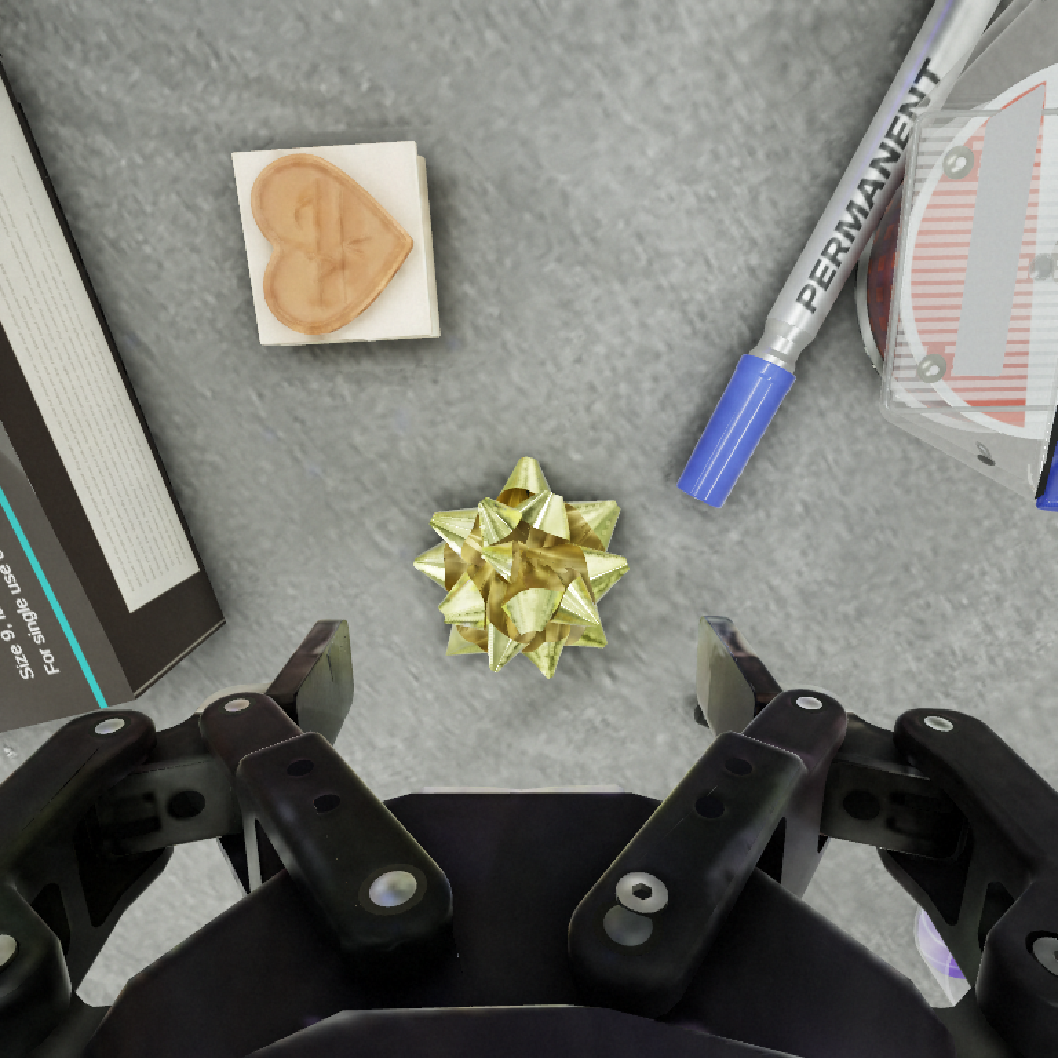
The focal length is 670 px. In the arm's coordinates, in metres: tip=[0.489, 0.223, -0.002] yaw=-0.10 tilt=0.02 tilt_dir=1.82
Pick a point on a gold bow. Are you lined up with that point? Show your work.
Gold bow: at (543, 594)
Going straight down, the gripper lands at: (527, 593)
Offset right in the picture ≈ 0.005 m
Offset up in the picture ≈ 0.000 m
Picture right, in the arm's axes = (cos(yaw), sin(yaw)) = (cos(-0.10), sin(-0.10)) = (0.995, -0.100)
Picture up, in the arm's axes = (-sin(yaw), cos(yaw)) = (0.100, 0.995)
Move = offset right · picture right + offset up · picture up = 0.005 · (0.995, -0.100) + 0.000 · (0.100, 0.995) = (0.005, -0.001) m
New position = tip + move = (0.489, 0.223) + (0.005, -0.001) = (0.494, 0.222) m
Length of the move = √(0.005² + (-0.001)²) = 0.005 m
Lined up (within 0.02 m)? 0.005 < 0.02, so yes
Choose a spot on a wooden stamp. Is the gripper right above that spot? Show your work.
Wooden stamp: at (324, 273)
Going straight down, the gripper lands at: (527, 593)
Offset right in the picture ≈ -0.056 m
Offset up in the picture ≈ 0.092 m
Picture right, in the arm's axes = (cos(yaw), sin(yaw)) = (cos(-0.10), sin(-0.10)) = (0.995, -0.100)
Picture up, in the arm's axes = (-sin(yaw), cos(yaw)) = (0.100, 0.995)
Move = offset right · picture right + offset up · picture up = -0.056 · (0.995, -0.100) + 0.092 · (0.100, 0.995) = (-0.047, 0.097) m
New position = tip + move = (0.489, 0.223) + (-0.047, 0.097) = (0.442, 0.320) m
Length of the move = √((-0.047)² + 0.097²) = 0.108 m
Lined up (within 0.02 m)? 0.108 ≥ 0.02, so no
